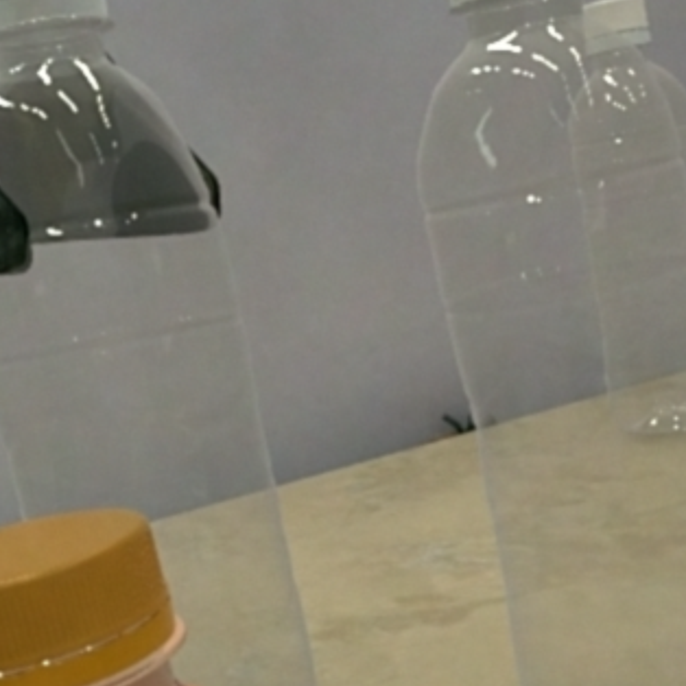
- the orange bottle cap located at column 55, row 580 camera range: 18.8cm
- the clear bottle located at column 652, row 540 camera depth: 31.9cm
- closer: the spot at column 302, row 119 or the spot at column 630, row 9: the spot at column 630, row 9
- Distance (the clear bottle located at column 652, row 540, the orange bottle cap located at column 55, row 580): 16.8cm
